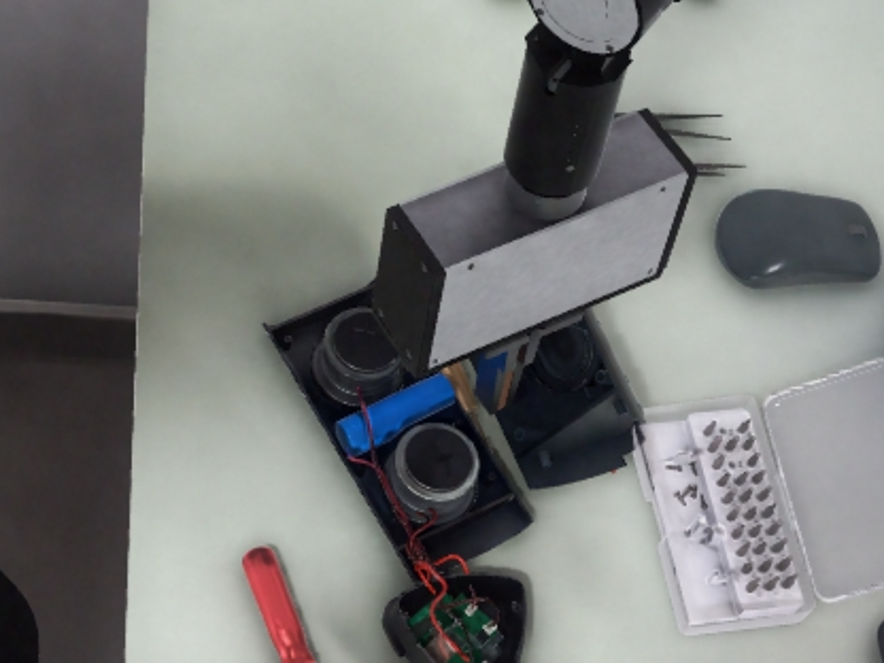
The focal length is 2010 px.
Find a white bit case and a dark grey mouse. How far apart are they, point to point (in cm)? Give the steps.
White bit case: at (838, 449), depth ≈ 106.5 cm
Dark grey mouse: at (776, 224), depth ≈ 113.6 cm
Gap across the image ≈ 12.2 cm
Depth gap = 113.6 − 106.5 = 7.1 cm
Total distance = √(gap across the image² + depth gap²) = √(12.2² + 7.1²) = 14.1 cm
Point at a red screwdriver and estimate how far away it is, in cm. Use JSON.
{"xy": [283, 619], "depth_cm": 100.7}
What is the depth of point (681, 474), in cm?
107.9
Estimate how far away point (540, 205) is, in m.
0.898
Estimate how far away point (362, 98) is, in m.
1.187
